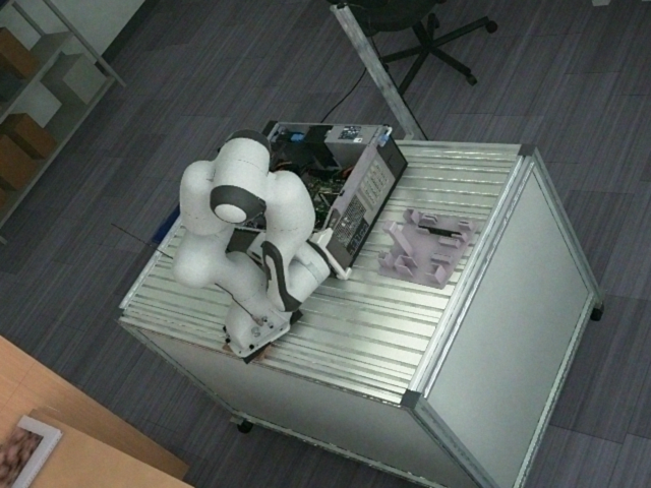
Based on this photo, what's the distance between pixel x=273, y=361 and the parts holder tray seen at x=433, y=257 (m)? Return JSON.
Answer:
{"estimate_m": 0.51}
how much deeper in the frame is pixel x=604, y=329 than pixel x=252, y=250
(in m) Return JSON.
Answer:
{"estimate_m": 0.51}
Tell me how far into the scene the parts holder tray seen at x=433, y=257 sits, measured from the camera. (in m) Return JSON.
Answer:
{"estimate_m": 2.03}
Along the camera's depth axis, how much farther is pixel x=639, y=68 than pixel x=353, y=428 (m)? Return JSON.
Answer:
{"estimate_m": 0.91}
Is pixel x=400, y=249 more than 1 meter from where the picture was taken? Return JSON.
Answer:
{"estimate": true}
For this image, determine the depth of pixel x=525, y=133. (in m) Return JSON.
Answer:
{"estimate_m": 3.35}
